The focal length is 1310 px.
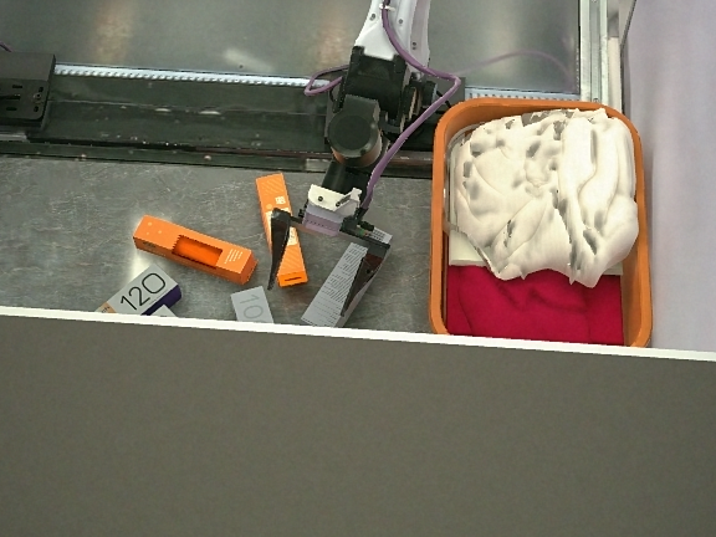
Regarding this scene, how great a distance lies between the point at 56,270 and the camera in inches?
69.43

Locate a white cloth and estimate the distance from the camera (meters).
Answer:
(555,182), 1.627 meters

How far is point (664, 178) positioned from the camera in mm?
1565

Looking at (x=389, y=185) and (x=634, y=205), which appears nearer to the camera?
(x=634, y=205)

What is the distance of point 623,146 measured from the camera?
5.413ft

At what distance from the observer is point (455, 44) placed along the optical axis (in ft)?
6.393

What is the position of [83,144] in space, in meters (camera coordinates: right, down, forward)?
(-0.396, -0.179, 1.893)

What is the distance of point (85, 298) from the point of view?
1741mm

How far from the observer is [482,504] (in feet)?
2.906

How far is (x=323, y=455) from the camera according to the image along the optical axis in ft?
2.722

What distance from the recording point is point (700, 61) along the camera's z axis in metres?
1.404

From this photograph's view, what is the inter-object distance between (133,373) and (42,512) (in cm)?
28.3

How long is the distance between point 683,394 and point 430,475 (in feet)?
0.650

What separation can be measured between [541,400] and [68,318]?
26.2 centimetres

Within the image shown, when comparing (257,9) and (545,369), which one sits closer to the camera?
(545,369)

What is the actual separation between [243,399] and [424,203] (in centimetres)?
108.0

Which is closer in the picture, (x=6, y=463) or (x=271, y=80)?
(x=6, y=463)

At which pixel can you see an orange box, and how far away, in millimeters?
[153,236], 1753 millimeters

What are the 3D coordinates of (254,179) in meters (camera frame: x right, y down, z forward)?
(-0.146, -0.125, 1.837)
